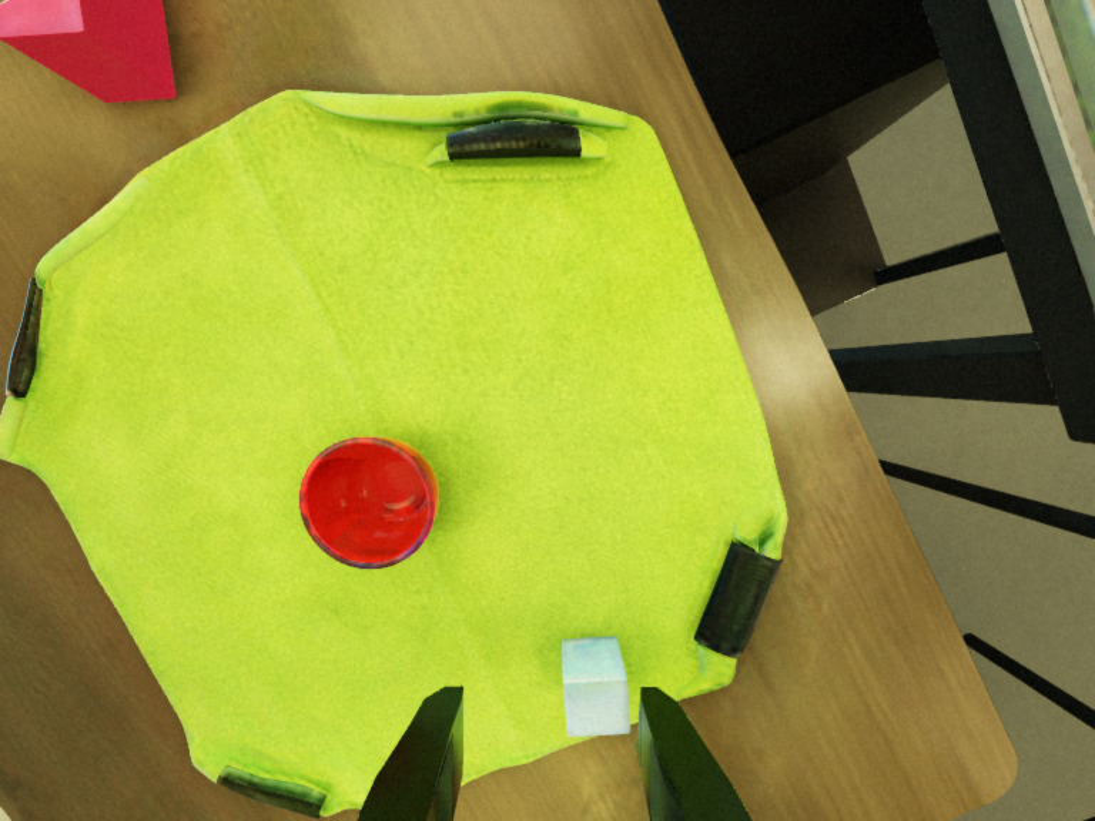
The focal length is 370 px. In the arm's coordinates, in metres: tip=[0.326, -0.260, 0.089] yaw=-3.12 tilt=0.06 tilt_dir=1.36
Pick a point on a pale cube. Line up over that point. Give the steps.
Pale cube: pixel (593, 689)
Going straight down, the gripper lands at: (550, 623)
Gap right in the picture ≈ 0.016 m
Gap up in the picture ≈ -0.008 m
Picture right, in the arm's axes = (cos(yaw), sin(yaw)) = (cos(-3.12), sin(-3.12)) = (-1.000, -0.022)
Picture up, in the arm's axes = (-sin(yaw), cos(yaw)) = (0.022, -1.000)
Move = gap right × picture right + gap up × picture up = 0.016 × (-1.000, -0.022) + (-0.008) × (0.022, -1.000) = (-0.016, 0.008) m
Goal = tip + move = (0.326, -0.260) + (-0.016, 0.008) = (0.310, -0.252) m
Length of the move = √((-0.016)² + 0.008²) = 0.018 m
Lined up before the move (within 0.02 m)? 0.018 < 0.02, so yes
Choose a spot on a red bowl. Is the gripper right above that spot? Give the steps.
Red bowl: pixel (381, 509)
Going straight down, the gripper lands at: (550, 623)
Gap right in the picture ≈ -0.071 m
Gap up in the picture ≈ 0.054 m
Picture right, in the arm's axes = (cos(yaw), sin(yaw)) = (cos(-3.12), sin(-3.12)) = (-1.000, -0.022)
Picture up, in the arm's axes = (-sin(yaw), cos(yaw)) = (0.022, -1.000)
Move = gap right × picture right + gap up × picture up = -0.071 × (-1.000, -0.022) + 0.054 × (0.022, -1.000) = (0.072, -0.052) m
Goal = tip + move = (0.326, -0.260) + (0.072, -0.052) = (0.398, -0.312) m
Length of the move = √(0.072² + (-0.052)²) = 0.089 m
Lined up (within 0.02 m)? 0.089 ≥ 0.02, so no
